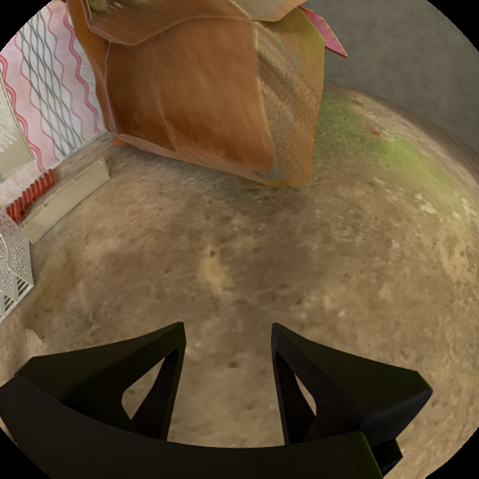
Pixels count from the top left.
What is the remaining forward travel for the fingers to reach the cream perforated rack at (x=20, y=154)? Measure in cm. 12.9
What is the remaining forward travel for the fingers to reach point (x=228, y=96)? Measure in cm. 29.6
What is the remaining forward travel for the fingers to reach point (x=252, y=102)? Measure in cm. 29.0
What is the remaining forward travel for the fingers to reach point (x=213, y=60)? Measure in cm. 25.0
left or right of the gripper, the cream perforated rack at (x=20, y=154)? left
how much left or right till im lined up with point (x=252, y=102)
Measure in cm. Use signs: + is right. 3.0
